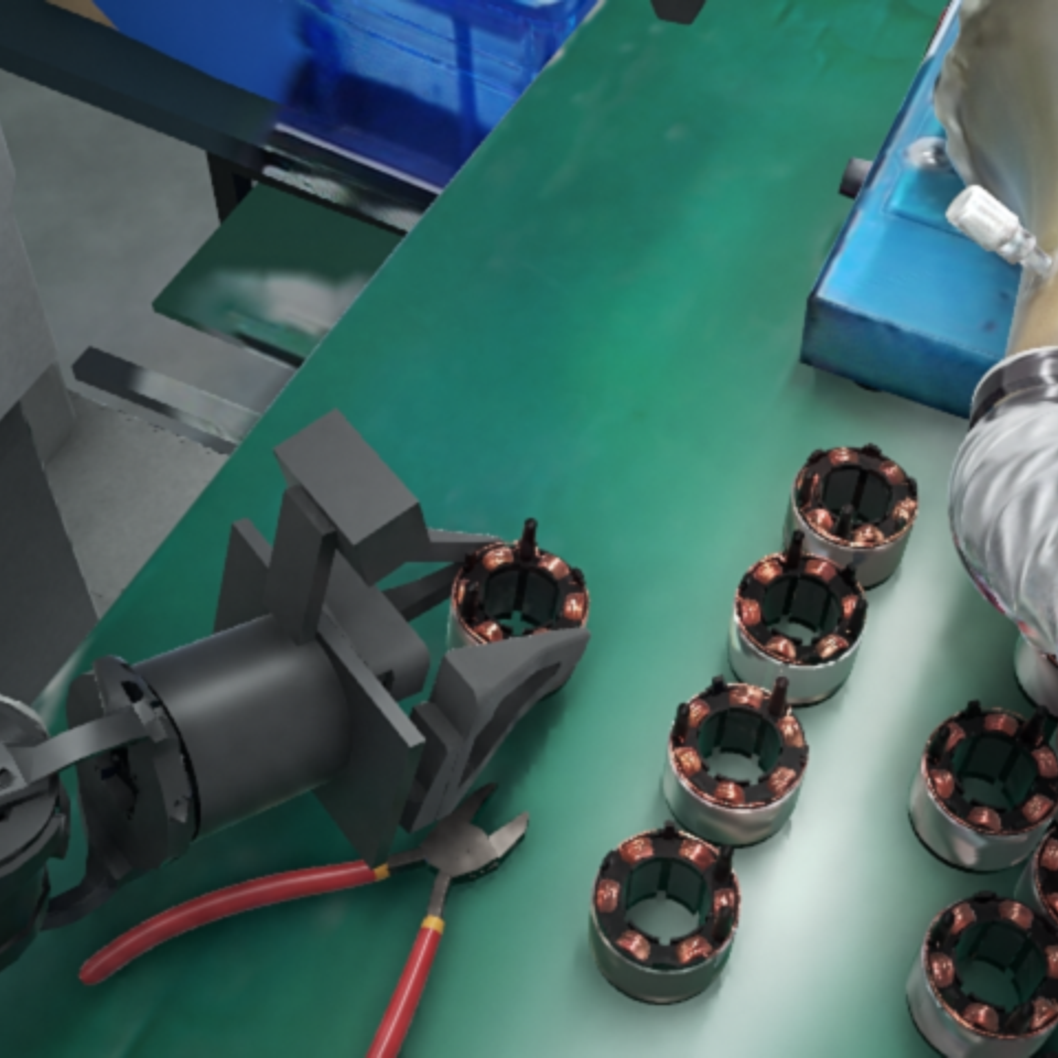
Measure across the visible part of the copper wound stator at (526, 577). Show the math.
Real size ≈ 4.6 cm
Opposite edges: (452, 591), (577, 568)
Size in the image = √((577 − 452)² + (591 − 568)²) = 127 px
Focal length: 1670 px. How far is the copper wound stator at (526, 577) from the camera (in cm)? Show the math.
Depth = focal length × real size ÷ size in the image = 1670 × 4.6 ÷ 127 = 60.5 cm
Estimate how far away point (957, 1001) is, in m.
0.531
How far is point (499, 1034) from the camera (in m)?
0.552
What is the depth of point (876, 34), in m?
0.867
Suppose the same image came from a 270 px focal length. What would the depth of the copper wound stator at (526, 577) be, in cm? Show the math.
Depth = focal length × real size ÷ size in the image = 270 × 4.6 ÷ 127 = 9.8 cm
